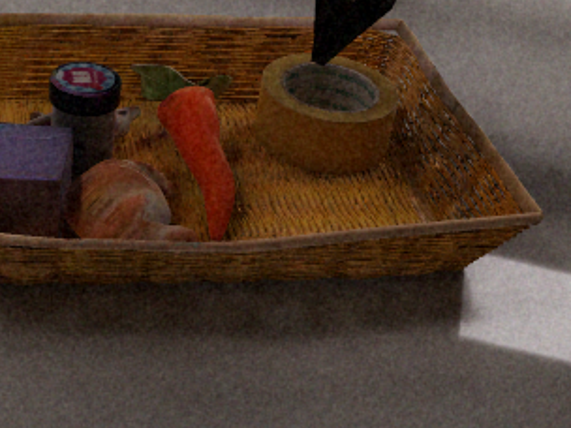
**Question:** Camera-to-yellow tape at 297,94 range?
**Answer:** 0.862 m

**Question:** camera to the orange carrot at 175,111 distance pls
**Answer:** 0.785 m

**Question:** Pixel 44,85 — depth?
**Answer:** 0.834 m

**Question:** Estimate depth: pixel 278,254.
**Answer:** 0.649 m

**Question:** Quick one: depth of pixel 352,184?
**Answer:** 0.804 m

**Question:** How far away does pixel 361,252 sit from the point where this was shot?
**Answer:** 0.675 m

**Question:** What's the range from the camera to pixel 61,220?
**Answer:** 0.682 m

